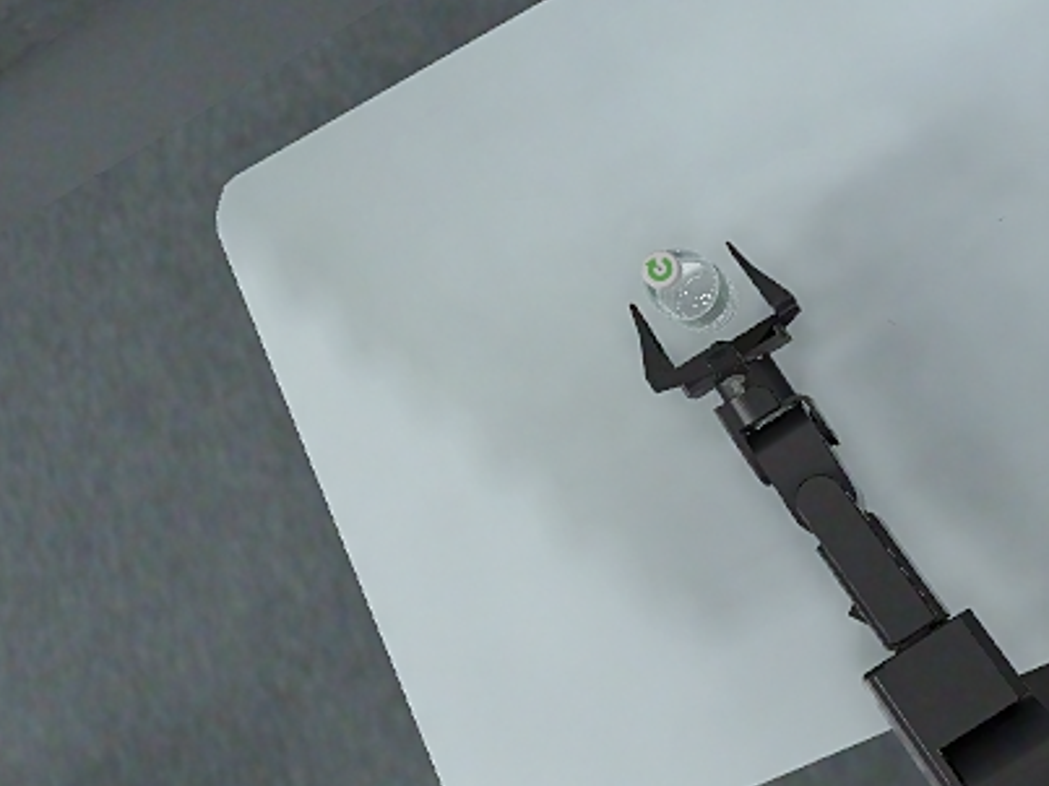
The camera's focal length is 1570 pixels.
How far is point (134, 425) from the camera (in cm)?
249.7
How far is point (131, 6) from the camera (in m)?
2.620
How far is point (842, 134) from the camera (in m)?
1.472
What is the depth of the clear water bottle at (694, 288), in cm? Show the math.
True size ≈ 5.7 cm
Endpoints: (671, 317), (713, 265)
Apparent size = √((713 - 671)² + (317 - 265)²) = 67 px
Depth = focal length · true size / apparent size = 1570 · 5.7 / 67 = 133.6 cm
